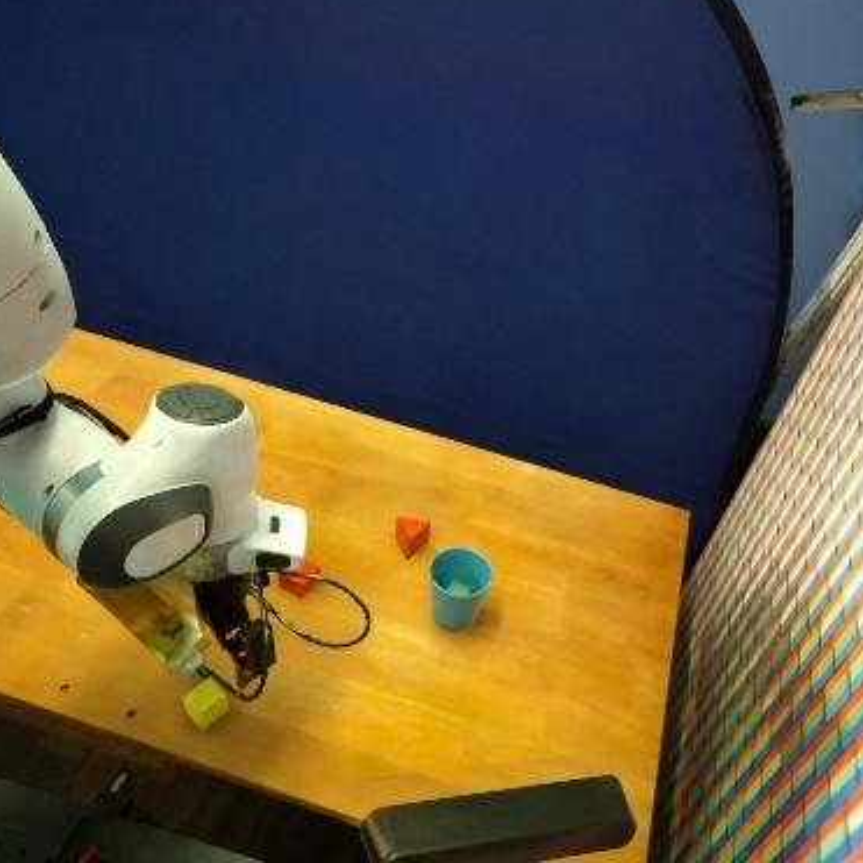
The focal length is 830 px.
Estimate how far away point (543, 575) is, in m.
1.127
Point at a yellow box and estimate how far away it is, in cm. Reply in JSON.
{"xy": [212, 708], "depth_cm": 87.8}
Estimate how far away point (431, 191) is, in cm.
128.0
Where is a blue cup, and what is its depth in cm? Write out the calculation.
Location: (466, 561)
Endpoints: (460, 546), (460, 632)
Apparent size = 632 − 546 = 86 px
Actual size ≈ 10.5 cm
Distance = focal length × actual size ÷ apparent size = 830 × 10.5 ÷ 86 = 101.3 cm
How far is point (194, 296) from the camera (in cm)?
150.9
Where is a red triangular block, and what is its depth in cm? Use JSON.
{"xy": [419, 531], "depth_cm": 109.8}
